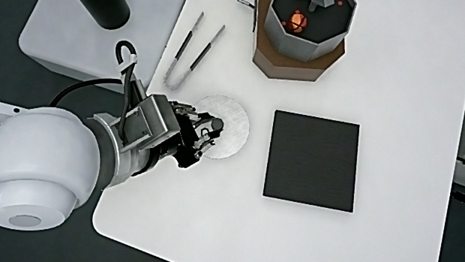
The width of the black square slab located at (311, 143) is 6.3 in.
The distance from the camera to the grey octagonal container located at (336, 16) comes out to 20.7 in.
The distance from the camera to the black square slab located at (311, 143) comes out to 23.4 in.
